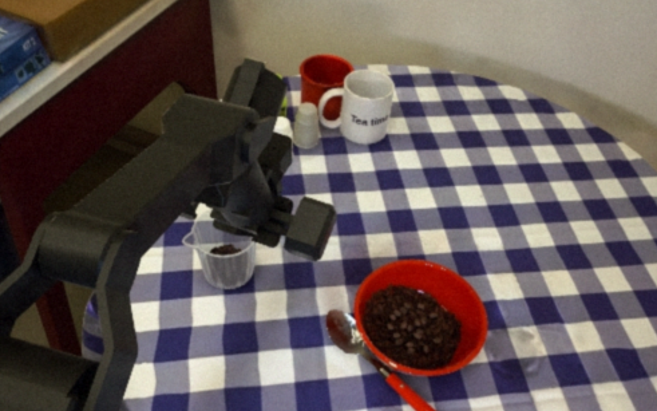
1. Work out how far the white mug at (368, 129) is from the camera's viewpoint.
97.6 centimeters
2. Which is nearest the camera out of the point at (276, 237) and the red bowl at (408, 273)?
the point at (276, 237)
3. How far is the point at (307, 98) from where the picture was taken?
101.3 centimeters
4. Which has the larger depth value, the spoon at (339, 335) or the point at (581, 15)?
the point at (581, 15)
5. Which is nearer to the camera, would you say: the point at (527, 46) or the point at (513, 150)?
the point at (513, 150)
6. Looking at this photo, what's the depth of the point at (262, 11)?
143.8 centimeters
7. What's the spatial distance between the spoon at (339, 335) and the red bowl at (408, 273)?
12.2 centimeters
